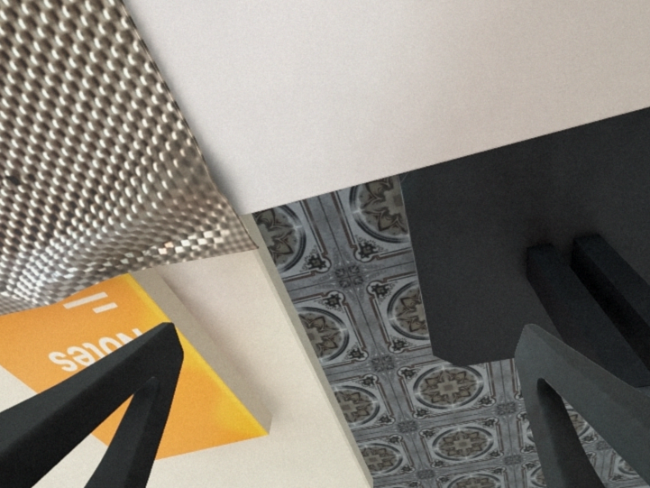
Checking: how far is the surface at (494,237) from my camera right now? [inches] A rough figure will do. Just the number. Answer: 30
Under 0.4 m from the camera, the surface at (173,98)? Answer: Yes
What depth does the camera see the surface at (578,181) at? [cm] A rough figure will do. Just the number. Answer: 68
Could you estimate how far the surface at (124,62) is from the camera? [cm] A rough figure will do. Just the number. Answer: 17
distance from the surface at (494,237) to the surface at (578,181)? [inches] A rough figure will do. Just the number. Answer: 7
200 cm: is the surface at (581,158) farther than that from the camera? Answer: No
